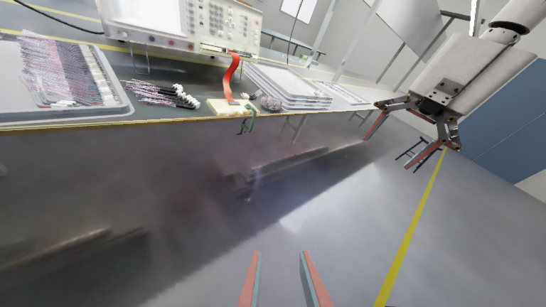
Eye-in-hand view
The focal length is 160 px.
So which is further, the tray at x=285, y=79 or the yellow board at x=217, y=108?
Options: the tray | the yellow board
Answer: the tray
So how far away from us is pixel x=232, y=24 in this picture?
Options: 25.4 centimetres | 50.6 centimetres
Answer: 50.6 centimetres
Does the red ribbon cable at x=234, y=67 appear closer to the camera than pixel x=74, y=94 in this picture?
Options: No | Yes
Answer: No
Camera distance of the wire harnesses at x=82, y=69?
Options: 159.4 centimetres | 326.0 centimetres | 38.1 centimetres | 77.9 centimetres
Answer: 38.1 centimetres
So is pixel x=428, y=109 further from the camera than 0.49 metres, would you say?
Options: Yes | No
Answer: No
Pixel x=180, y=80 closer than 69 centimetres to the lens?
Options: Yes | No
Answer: Yes
